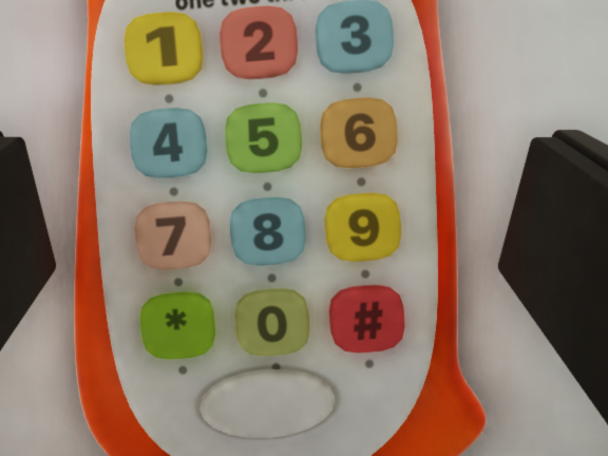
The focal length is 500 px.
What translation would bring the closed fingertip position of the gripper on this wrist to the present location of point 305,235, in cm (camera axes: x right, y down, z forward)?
(0.4, 0.5, 0.3)

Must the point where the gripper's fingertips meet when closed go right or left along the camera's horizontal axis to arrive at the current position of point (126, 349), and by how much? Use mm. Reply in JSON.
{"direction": "left", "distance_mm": 25}

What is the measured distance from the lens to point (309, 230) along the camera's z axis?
8.0cm

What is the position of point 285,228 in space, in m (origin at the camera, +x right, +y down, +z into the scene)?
(-0.003, 0.000, 0.078)

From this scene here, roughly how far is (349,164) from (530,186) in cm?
2.6

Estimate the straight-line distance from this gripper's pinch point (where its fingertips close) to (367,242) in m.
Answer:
0.016

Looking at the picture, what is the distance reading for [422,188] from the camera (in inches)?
3.16

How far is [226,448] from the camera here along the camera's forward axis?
81mm

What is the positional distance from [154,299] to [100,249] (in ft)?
0.039

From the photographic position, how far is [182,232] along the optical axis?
0.077m

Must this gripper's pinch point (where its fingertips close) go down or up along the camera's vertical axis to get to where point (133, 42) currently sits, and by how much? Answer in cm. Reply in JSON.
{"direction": "up", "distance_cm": 2.5}

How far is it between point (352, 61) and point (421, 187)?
0.022 m

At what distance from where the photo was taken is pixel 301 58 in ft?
0.255

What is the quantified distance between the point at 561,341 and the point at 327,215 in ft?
0.116

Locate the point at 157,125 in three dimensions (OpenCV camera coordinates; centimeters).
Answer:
(-2.3, -1.6, 7.6)

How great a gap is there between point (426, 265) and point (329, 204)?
1.9cm

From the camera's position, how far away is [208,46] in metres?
0.077

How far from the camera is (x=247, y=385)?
7.9 cm

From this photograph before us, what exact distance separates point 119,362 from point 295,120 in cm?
4.8

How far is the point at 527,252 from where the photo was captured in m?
0.073

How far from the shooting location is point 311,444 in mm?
82

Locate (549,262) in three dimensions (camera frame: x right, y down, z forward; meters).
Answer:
(0.032, 0.004, 0.067)
